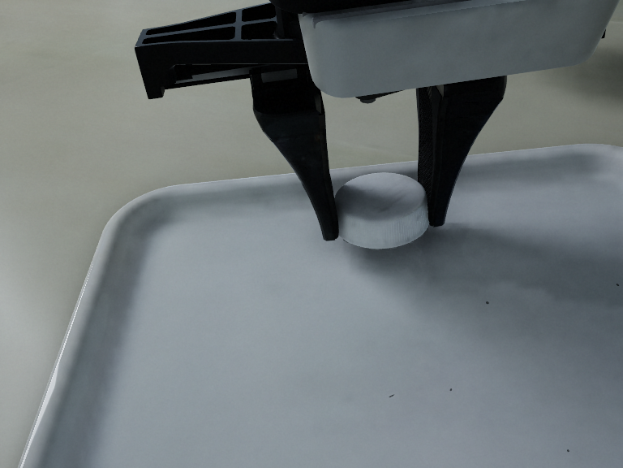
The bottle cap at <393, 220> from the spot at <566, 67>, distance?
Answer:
approximately 21.3 cm
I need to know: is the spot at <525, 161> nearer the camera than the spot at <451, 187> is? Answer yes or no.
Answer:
no
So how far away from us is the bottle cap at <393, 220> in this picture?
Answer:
approximately 25.4 cm
